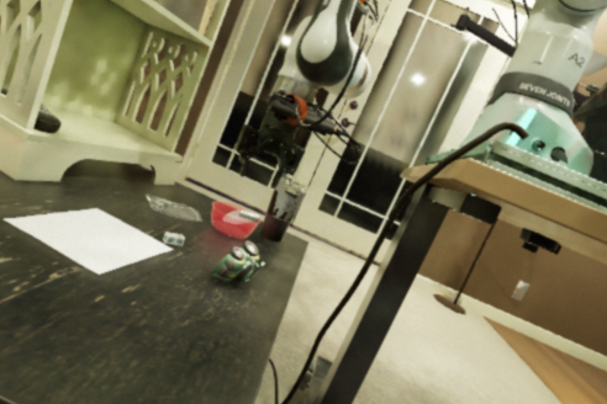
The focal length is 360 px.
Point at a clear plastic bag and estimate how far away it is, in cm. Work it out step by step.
Location: (194, 214)
Edge pixels: (149, 202), (200, 216)
Span in the image = √((200 − 149)² + (216 − 202)²) = 53 px
True span ≈ 11.3 cm
Distance from the camera = focal length × true span / span in the image = 360 × 11.3 / 53 = 76.8 cm
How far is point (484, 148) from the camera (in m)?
0.458
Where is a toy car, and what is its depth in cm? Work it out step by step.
Location: (231, 264)
Edge pixels: (222, 282), (257, 247)
Span in the image = √((257 − 222)² + (282 − 247)²) = 49 px
True span ≈ 8.2 cm
Distance from the camera = focal length × true span / span in the image = 360 × 8.2 / 49 = 60.2 cm
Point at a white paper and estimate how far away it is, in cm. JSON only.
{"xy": [122, 246], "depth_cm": 55.5}
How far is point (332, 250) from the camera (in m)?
2.598
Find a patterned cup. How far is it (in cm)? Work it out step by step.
Location: (281, 193)
Edge pixels: (266, 238), (292, 187)
Span in the image = √((292 − 266)² + (238 − 187)²) = 57 px
True span ≈ 14.5 cm
Distance from the camera = focal length × true span / span in the image = 360 × 14.5 / 57 = 91.6 cm
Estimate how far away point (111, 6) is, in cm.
90.5
